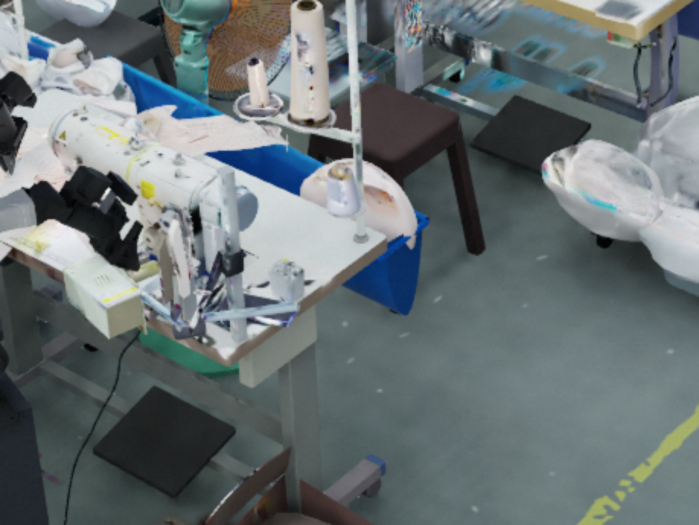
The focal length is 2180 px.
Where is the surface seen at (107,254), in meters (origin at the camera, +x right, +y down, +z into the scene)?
(-0.480, -0.015, 4.330)

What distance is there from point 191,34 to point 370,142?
65.8cm

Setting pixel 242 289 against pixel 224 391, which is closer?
pixel 242 289

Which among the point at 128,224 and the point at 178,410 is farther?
the point at 178,410

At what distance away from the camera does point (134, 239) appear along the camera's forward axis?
433.7cm

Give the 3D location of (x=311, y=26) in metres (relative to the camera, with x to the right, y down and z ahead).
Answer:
(-0.079, -0.492, 4.547)

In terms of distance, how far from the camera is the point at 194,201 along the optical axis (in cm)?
460.2

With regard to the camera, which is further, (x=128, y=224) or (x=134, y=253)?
(x=128, y=224)

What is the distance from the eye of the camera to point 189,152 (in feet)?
16.786

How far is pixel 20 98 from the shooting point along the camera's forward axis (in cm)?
490.0

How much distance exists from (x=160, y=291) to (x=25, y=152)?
2.617ft

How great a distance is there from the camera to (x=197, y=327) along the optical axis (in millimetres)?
4460

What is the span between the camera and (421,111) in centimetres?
586.6

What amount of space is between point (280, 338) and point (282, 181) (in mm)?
659

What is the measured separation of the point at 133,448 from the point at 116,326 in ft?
3.163

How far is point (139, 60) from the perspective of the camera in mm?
6513

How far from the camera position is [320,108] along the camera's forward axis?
466.2 centimetres
